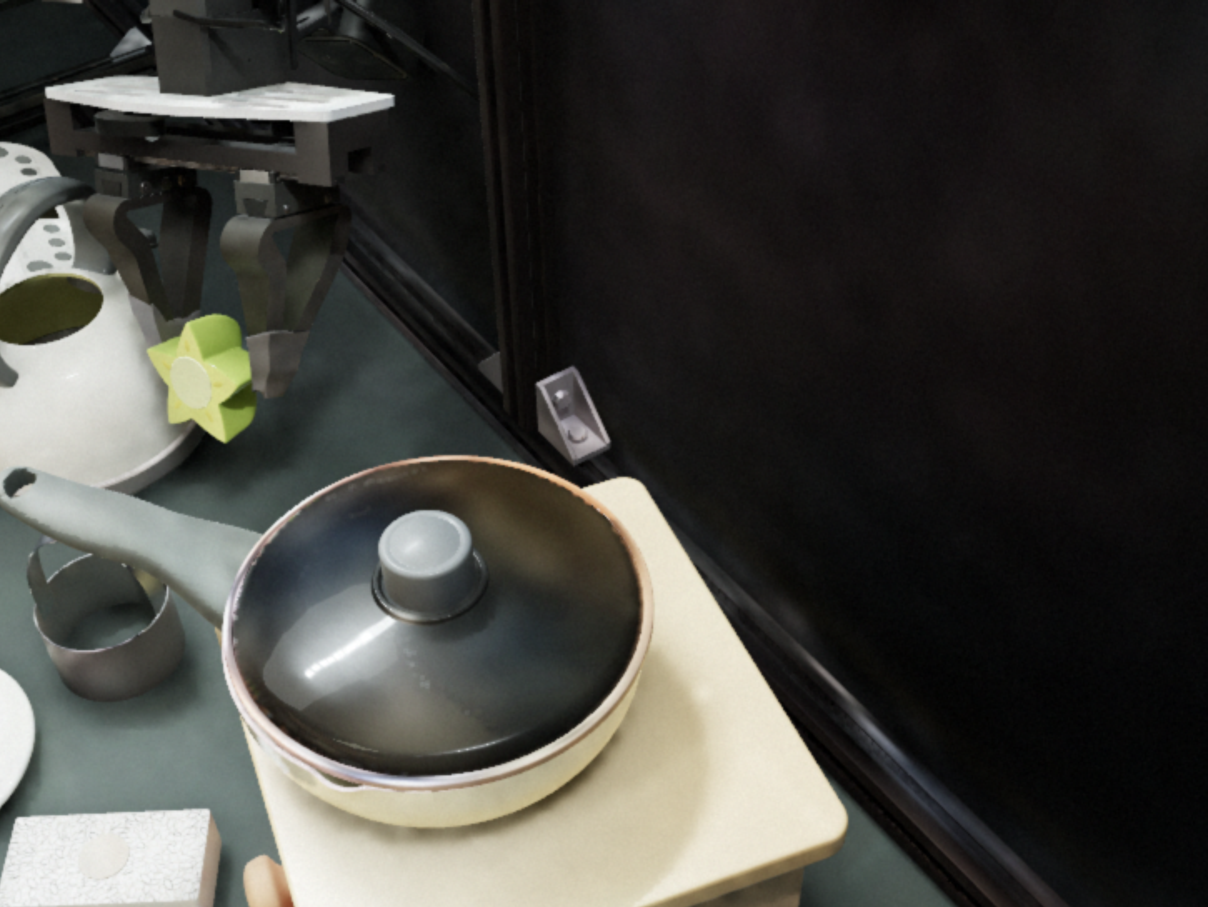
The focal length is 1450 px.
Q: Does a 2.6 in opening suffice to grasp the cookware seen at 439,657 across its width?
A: no
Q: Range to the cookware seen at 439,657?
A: 15.0 in
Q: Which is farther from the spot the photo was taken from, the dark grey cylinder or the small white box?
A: the dark grey cylinder
